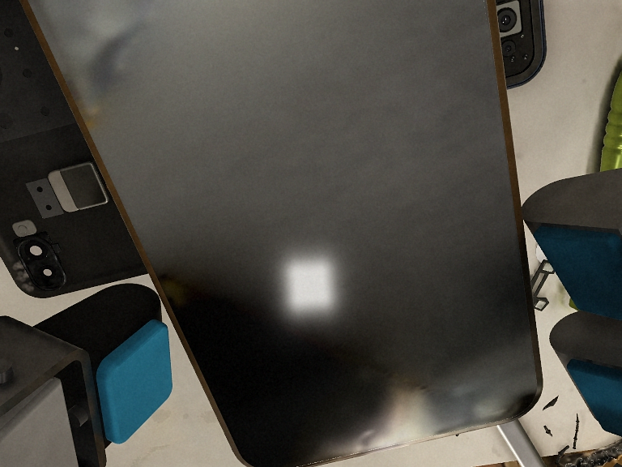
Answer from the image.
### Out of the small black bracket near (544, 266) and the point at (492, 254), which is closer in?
The point at (492, 254)

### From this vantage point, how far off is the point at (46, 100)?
182 mm

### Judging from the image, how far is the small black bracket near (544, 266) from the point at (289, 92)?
152 mm

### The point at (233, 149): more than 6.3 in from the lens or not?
No

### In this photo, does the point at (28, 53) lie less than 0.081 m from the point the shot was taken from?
No

